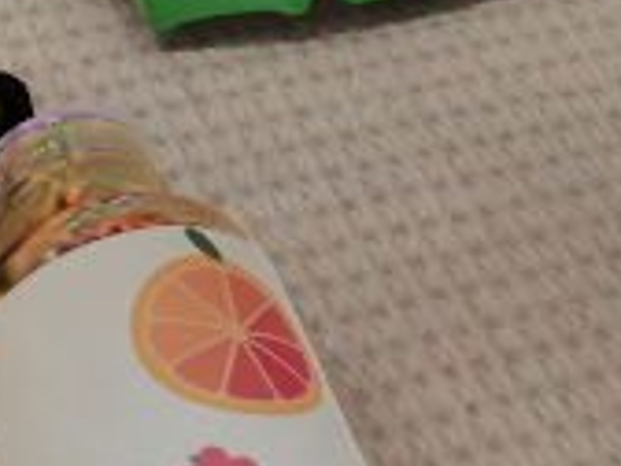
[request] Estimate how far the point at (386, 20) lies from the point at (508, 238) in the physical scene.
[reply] Around 84 millimeters.
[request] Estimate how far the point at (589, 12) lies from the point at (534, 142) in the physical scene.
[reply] Around 57 millimeters.
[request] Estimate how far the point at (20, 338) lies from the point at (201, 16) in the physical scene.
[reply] Around 161 millimeters.
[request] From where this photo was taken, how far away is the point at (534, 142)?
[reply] Around 515 millimeters.
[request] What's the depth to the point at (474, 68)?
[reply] Around 532 millimeters.
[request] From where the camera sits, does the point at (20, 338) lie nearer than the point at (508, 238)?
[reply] Yes.
